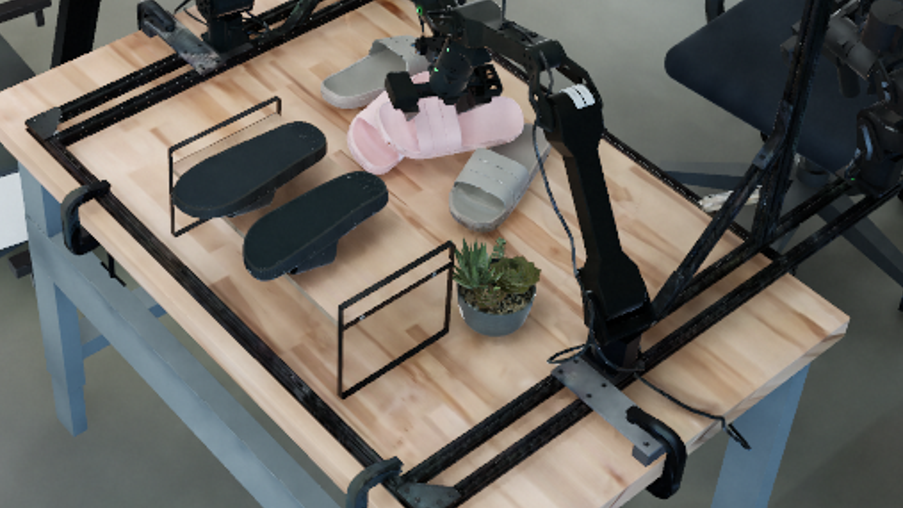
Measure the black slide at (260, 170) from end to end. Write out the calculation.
Physical size ≈ 23.7 cm
Opposite edges: (177, 208), (327, 141)
Size in the image = √((327 − 177)² + (208 − 141)²) = 164 px
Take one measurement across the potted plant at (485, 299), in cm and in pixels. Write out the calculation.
Physical size ≈ 11.5 cm
Opposite edges: (475, 331), (500, 256)
Size in the image = √((500 − 475)² + (331 − 256)²) = 79 px
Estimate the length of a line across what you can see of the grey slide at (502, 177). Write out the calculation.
Physical size ≈ 10.3 cm
Opposite edges: (470, 157), (525, 193)
Size in the image = √((525 − 470)² + (193 − 157)²) = 66 px
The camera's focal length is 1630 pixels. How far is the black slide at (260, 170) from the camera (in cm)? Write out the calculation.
Depth = focal length × physical size / size in the image = 1630 × 23.7 / 164 = 235.6 cm
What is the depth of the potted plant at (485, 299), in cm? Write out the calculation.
Depth = focal length × physical size / size in the image = 1630 × 11.5 / 79 = 237.3 cm
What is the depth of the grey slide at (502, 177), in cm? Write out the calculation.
Depth = focal length × physical size / size in the image = 1630 × 10.3 / 66 = 254.4 cm
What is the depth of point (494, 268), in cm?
231.2
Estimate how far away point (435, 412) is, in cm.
224.0
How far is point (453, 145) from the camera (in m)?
2.570
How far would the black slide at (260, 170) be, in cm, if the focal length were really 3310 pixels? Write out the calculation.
Depth = focal length × physical size / size in the image = 3310 × 23.7 / 164 = 478.3 cm
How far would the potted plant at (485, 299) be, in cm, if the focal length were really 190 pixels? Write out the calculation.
Depth = focal length × physical size / size in the image = 190 × 11.5 / 79 = 27.7 cm
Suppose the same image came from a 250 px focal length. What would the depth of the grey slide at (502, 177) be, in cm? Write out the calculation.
Depth = focal length × physical size / size in the image = 250 × 10.3 / 66 = 39.0 cm
